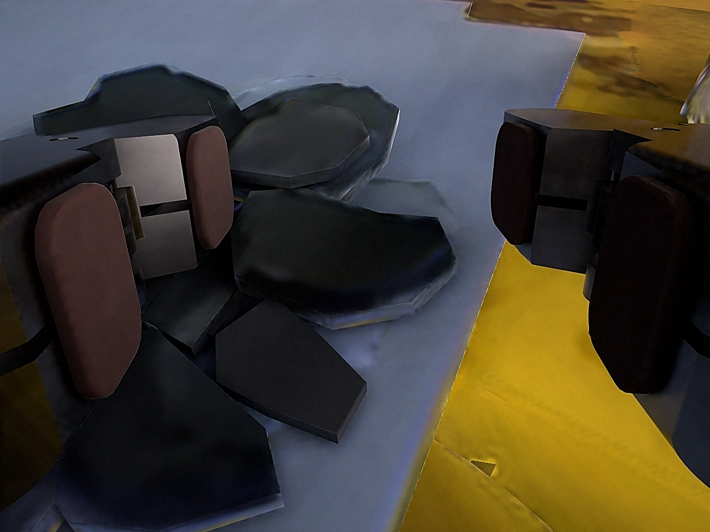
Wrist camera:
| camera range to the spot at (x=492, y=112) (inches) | 9 |
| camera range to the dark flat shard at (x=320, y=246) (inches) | 6 |
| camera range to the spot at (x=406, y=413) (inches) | 5 |
